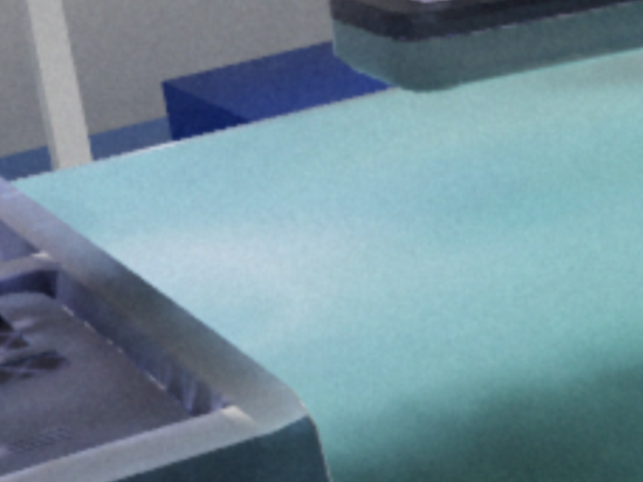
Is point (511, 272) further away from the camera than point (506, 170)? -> No
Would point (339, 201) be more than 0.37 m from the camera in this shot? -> Yes
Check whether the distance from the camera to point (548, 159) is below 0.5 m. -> No
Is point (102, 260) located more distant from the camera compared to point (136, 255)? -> No
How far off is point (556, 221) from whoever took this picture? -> 0.561 m
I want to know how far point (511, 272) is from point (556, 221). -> 0.040 m
